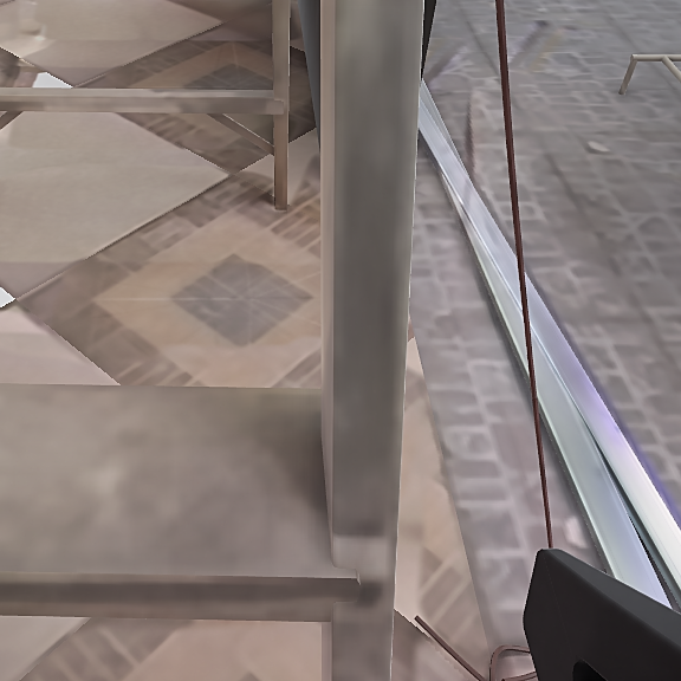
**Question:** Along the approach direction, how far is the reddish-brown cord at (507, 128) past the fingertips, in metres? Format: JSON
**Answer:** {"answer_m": 0.260}

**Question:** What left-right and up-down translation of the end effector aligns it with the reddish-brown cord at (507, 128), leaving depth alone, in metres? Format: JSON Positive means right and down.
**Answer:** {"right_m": 0.129, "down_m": -0.021}

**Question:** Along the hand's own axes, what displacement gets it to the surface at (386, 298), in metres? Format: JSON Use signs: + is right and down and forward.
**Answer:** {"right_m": 0.046, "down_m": -0.002, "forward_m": 0.108}

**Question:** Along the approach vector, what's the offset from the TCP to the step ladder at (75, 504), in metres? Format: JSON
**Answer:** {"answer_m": 0.131}

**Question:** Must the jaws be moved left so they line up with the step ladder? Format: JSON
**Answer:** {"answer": true}

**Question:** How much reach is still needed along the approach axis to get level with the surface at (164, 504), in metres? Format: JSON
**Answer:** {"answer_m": 0.131}

